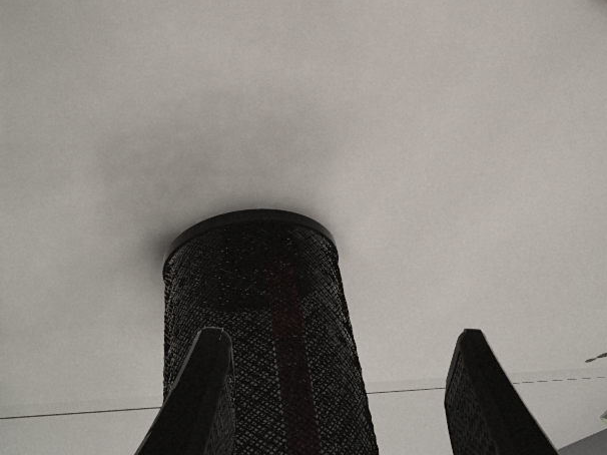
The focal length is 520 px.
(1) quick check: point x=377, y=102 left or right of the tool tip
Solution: Right.
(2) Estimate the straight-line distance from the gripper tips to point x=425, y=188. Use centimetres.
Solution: About 12.6 centimetres.
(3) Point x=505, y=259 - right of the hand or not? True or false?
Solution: True.
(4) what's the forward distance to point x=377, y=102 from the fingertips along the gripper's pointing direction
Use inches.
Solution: About 3.8 inches.
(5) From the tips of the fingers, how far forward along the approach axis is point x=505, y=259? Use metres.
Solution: About 0.138 metres.
